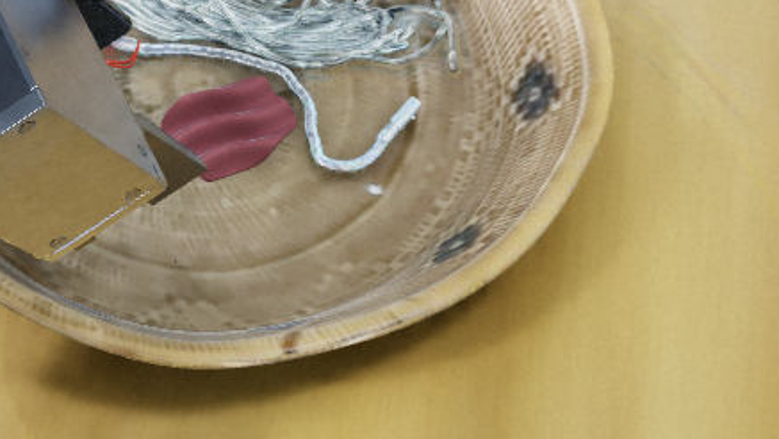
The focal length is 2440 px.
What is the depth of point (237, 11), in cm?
99.0
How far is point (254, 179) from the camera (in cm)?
95.4
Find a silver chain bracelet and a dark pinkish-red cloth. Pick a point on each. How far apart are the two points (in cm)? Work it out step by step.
Silver chain bracelet: pixel (221, 56), depth ≈ 97.7 cm
Dark pinkish-red cloth: pixel (237, 138), depth ≈ 96.0 cm
Difference across the image ≈ 3.4 cm
Depth difference = 97.7 - 96.0 = 1.7 cm
Straight-line distance = √(difference across the image² + depth difference²) = √(3.4² + 1.7²) = 3.8 cm
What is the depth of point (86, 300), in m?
0.911
